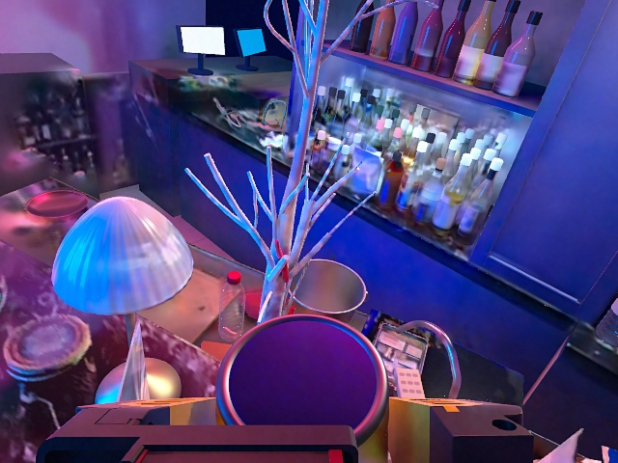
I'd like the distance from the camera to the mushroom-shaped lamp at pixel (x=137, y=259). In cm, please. I'd say 39.7 cm.
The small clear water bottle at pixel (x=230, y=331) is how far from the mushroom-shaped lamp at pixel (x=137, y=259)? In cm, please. About 60.7 cm.
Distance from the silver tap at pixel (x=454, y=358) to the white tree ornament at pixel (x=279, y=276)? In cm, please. Best guess: 24.7 cm.
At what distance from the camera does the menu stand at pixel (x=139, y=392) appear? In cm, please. Approximately 42.5 cm.
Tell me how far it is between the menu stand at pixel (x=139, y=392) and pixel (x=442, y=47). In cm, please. About 138.9 cm, straight-line.
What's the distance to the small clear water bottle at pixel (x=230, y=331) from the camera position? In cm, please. It's about 96.6 cm away.
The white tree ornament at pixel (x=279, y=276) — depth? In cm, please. 41.5 cm, roughly.
